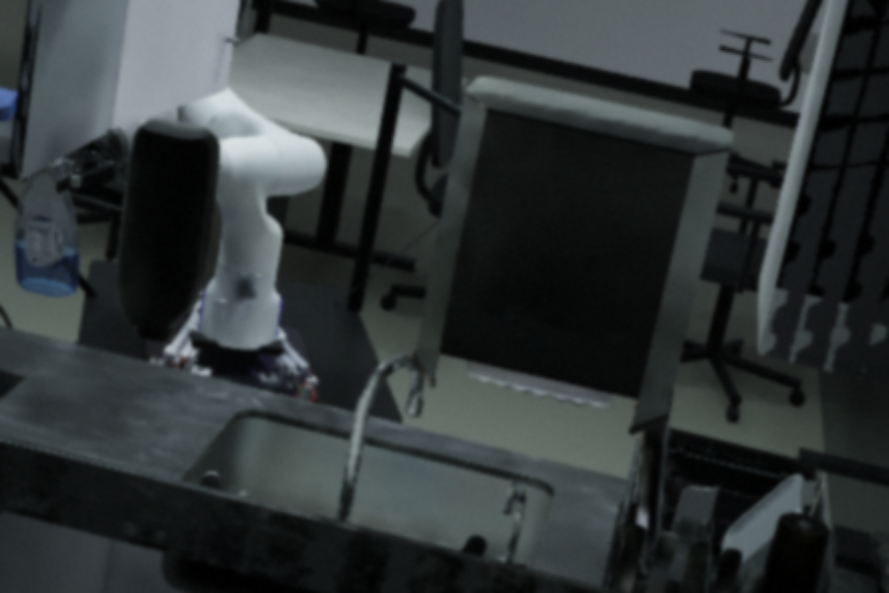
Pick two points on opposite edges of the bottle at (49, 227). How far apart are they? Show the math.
True size ≈ 10.4 cm
Opposite edges: (14, 227), (78, 227)
Apparent size = 78 - 14 = 64 px
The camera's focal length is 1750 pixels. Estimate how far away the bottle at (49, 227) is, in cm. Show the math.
Distance = focal length · true size / apparent size = 1750 · 10.4 / 64 = 284.4 cm
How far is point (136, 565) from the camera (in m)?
3.02
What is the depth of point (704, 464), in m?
2.63
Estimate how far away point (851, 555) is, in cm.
268.3
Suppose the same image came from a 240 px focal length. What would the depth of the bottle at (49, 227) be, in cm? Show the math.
Distance = focal length · true size / apparent size = 240 · 10.4 / 64 = 39.0 cm
